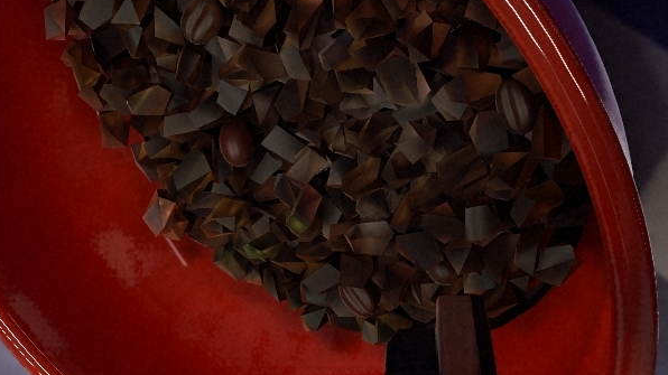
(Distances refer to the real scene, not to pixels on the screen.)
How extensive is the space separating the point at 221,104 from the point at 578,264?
7.9 cm

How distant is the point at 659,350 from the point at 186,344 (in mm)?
108

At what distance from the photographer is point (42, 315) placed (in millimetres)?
261

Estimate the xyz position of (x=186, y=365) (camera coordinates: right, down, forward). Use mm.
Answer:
(-34, 41, 267)

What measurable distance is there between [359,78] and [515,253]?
43 mm

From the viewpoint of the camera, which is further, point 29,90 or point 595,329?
point 29,90

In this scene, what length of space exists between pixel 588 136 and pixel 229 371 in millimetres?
140

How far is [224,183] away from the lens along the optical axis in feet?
0.83

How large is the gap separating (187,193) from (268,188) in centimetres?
1.8

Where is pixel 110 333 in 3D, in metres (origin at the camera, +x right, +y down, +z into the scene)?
(-0.051, 0.033, 0.266)

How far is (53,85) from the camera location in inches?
10.15

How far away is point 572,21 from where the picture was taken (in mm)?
169

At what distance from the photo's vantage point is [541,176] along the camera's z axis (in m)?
0.21

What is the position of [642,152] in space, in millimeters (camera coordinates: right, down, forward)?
(58, -7, 213)

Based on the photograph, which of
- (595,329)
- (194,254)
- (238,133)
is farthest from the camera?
(194,254)

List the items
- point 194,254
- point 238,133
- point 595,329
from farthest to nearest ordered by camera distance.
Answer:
point 194,254
point 238,133
point 595,329

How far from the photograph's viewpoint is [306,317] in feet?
0.84

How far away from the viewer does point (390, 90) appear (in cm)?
20.2

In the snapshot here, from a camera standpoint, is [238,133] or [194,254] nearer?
[238,133]

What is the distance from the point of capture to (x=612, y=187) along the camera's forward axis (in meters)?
0.15

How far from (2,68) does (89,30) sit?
0.78 inches

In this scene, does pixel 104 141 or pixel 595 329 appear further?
pixel 104 141

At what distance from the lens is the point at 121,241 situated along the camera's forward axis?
0.27 m
